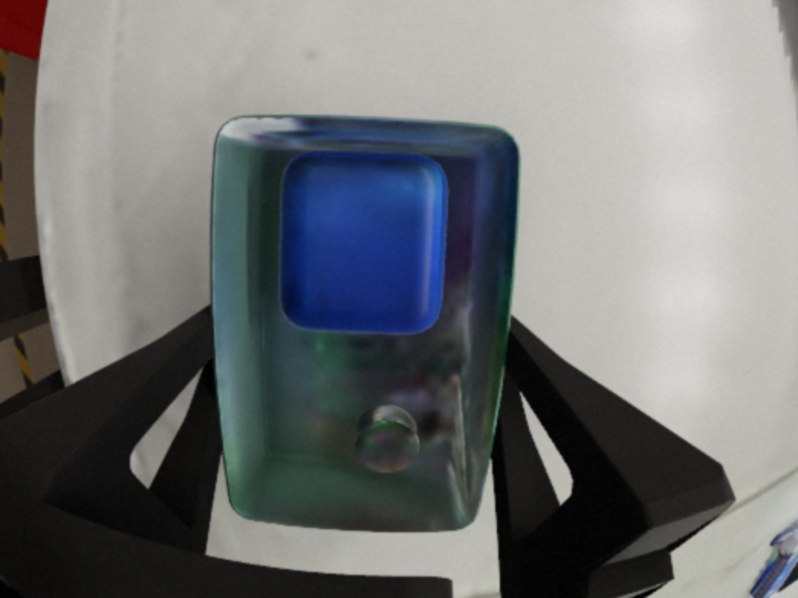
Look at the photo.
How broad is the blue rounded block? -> Best guess: 4.0 cm.
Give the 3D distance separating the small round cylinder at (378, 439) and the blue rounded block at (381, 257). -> The distance is about 5.8 cm.
